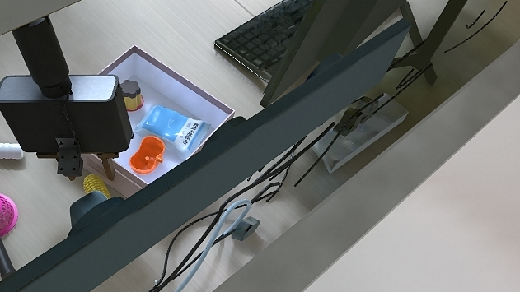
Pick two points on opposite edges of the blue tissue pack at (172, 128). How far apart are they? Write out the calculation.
Real size ≈ 10.0 cm
Endpoints: (145, 114), (199, 143)
Size in pixels = √((199 - 145)² + (143 - 114)²) = 61 px
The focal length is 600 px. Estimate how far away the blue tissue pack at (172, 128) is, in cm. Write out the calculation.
Distance from the camera = focal length · real size / size in pixels = 600 · 10.0 / 61 = 98.4 cm
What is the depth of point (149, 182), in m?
0.916
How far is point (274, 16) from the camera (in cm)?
113.3
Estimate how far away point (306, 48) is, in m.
0.839
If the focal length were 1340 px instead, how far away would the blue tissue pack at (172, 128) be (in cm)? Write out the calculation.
Distance from the camera = focal length · real size / size in pixels = 1340 · 10.0 / 61 = 219.7 cm
